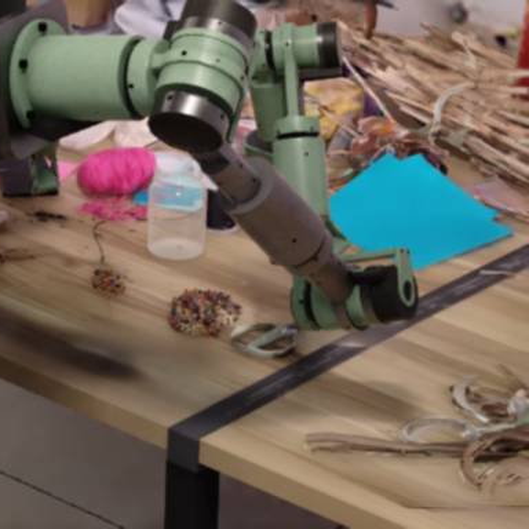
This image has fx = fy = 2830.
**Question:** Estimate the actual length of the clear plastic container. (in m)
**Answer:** At its longest, the clear plastic container measures roughly 0.13m.

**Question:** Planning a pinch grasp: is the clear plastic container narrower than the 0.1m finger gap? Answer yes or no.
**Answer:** Yes

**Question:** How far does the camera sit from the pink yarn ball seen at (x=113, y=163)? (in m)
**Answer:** The camera is separated from the pink yarn ball seen at (x=113, y=163) by 4.01m.

